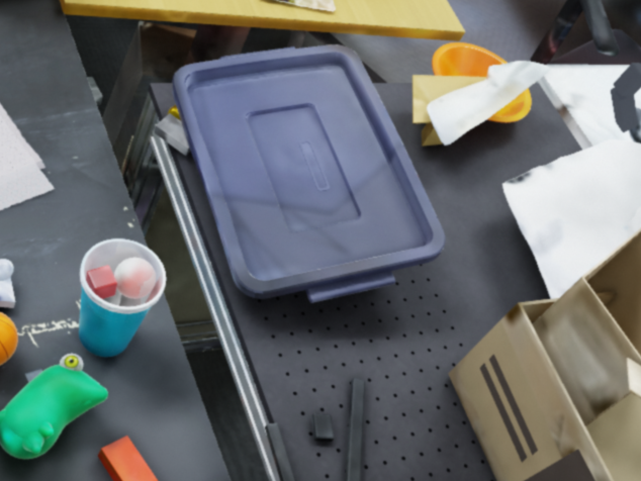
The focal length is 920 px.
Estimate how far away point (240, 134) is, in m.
1.18
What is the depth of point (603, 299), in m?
1.07
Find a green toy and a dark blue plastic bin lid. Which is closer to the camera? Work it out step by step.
Green toy: pixel (37, 427), depth ≈ 92.4 cm
Dark blue plastic bin lid: pixel (312, 175), depth ≈ 117.2 cm
Comparison: 92.4 < 117.2
Answer: green toy
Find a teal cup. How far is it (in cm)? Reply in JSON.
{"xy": [100, 325], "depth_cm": 100.9}
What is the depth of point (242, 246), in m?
1.09
